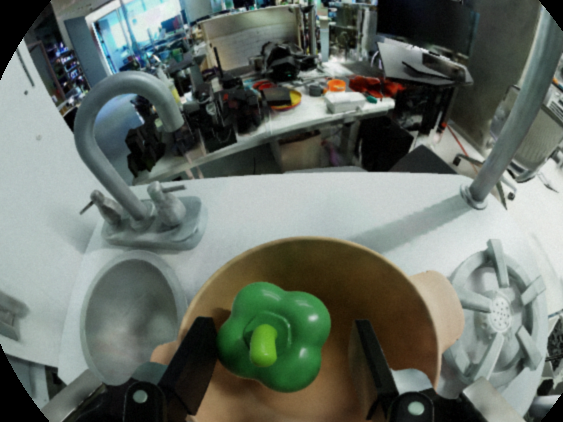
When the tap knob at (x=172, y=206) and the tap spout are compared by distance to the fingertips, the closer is the tap knob.
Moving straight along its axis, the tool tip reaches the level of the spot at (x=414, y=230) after 0.11 m.
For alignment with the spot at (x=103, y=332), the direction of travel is left.
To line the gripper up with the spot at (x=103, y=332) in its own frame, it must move 0.11 m down.
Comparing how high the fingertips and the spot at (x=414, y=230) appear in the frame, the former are lower.
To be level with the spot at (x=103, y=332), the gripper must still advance 0.06 m.
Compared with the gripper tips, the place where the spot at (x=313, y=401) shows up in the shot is lower.
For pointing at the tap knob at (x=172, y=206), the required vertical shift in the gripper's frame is up.
